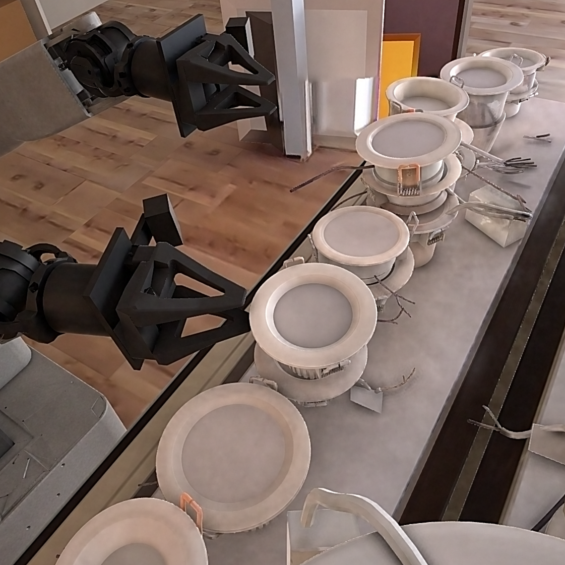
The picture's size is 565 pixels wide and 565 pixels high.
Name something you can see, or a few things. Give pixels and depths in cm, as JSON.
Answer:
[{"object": "white round downlight", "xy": [328, 308], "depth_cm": 39.9}, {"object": "white recessed downlight", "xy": [253, 453], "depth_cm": 36.7}]

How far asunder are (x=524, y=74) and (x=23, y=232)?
1898 mm

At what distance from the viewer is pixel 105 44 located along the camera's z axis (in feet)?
1.851

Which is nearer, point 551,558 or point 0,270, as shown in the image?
point 551,558

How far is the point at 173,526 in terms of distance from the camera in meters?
0.302

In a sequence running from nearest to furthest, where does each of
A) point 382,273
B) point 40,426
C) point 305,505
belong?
1. point 305,505
2. point 382,273
3. point 40,426

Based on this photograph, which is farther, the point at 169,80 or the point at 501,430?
the point at 169,80

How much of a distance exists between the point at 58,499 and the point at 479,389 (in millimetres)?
1017

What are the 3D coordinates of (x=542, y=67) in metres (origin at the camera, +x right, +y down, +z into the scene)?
(0.339, -0.281, 0.694)

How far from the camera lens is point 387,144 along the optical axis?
49.3 cm

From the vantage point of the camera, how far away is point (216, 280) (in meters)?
0.395

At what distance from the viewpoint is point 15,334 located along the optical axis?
1.447 ft

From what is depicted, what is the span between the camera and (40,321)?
1.340 ft

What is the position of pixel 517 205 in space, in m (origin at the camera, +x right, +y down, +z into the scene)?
(0.248, -0.081, 0.562)

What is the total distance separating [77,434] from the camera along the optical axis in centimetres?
116.2

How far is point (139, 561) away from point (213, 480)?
0.071 meters

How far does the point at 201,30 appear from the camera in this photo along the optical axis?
1.739 feet

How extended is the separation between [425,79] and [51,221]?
6.019 ft
